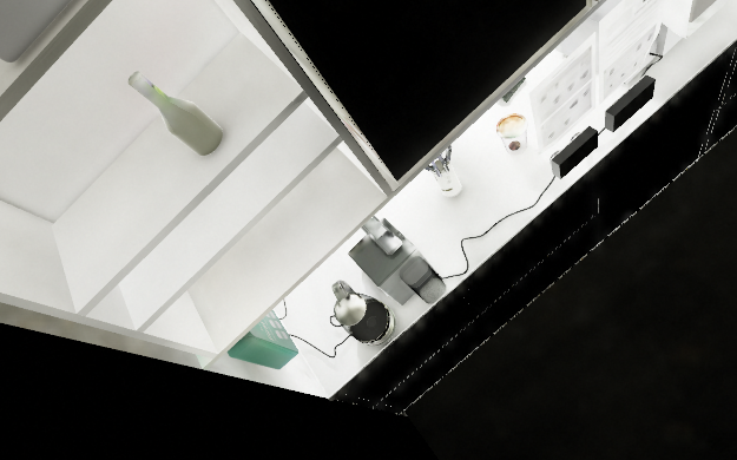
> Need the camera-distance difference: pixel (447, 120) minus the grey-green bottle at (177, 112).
Something like 0.34 meters.
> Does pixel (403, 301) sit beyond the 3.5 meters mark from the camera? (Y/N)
N
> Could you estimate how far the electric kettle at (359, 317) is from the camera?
The camera is 1.50 meters from the electric kettle at (359, 317).
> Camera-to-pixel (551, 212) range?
Its depth is about 1.72 meters.
